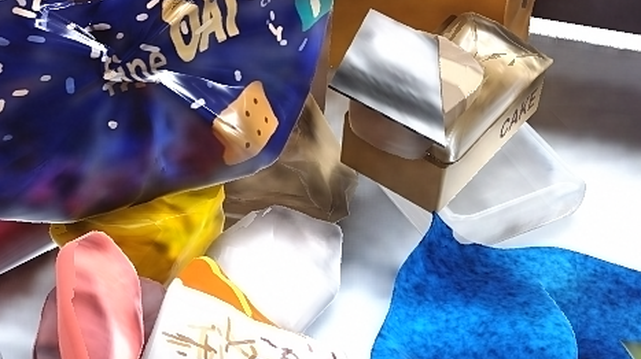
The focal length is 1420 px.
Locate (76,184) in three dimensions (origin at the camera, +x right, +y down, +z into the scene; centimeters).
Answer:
(-13.6, 0.3, 78.4)

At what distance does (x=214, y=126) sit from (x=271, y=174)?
0.091m

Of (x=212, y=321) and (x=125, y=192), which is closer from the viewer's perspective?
(x=212, y=321)

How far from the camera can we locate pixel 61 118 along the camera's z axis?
76.9cm

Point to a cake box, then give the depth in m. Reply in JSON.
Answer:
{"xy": [508, 69], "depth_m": 0.899}

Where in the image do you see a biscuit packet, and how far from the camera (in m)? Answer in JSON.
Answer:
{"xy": [181, 45], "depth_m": 0.785}

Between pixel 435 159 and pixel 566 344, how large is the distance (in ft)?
0.440

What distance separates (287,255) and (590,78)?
0.301m

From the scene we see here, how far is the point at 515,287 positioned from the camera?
0.860 meters

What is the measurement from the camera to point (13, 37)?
743 mm

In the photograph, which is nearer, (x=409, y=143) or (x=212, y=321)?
(x=212, y=321)

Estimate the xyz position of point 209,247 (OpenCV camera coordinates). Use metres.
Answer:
(-0.067, 0.041, 0.854)

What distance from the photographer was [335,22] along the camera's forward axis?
0.992m

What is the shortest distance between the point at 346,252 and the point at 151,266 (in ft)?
0.464

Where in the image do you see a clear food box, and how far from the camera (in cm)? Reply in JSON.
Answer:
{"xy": [533, 174], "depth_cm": 91.2}

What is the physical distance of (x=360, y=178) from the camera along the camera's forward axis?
0.948 metres

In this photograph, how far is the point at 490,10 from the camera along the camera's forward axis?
945 mm

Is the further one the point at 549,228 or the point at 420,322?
the point at 549,228

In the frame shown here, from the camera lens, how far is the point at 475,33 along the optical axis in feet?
3.008

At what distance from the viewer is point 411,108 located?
2.748 feet
